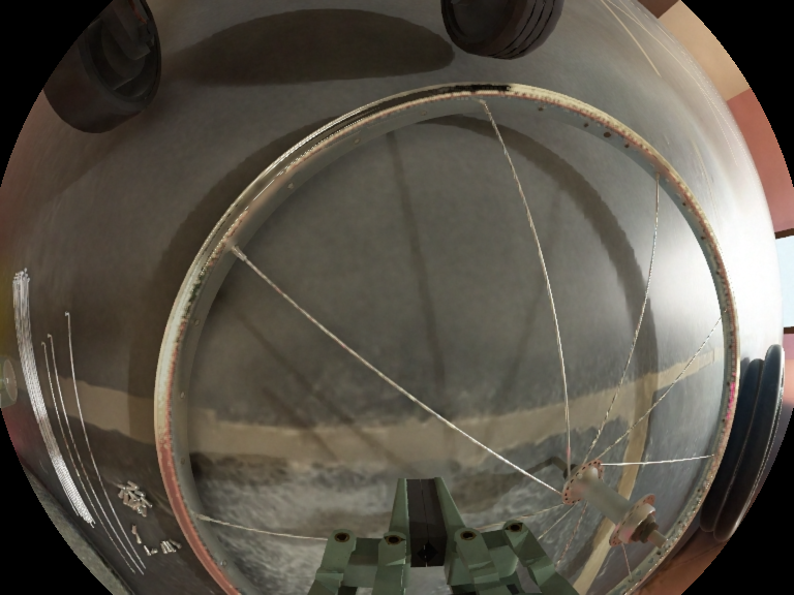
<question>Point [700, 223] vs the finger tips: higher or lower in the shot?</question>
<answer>higher</answer>
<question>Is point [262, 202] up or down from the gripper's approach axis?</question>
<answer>up</answer>
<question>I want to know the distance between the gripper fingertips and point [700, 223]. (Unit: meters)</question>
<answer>~0.390 m</answer>
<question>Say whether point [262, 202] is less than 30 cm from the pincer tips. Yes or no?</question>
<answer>yes</answer>
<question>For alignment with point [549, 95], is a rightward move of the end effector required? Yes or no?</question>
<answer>yes</answer>
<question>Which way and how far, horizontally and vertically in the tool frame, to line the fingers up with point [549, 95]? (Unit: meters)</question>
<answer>right 0.113 m / up 0.279 m</answer>
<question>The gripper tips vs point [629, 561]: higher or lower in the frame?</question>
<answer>higher</answer>
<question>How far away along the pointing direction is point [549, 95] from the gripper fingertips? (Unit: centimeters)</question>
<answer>~1.7 cm</answer>
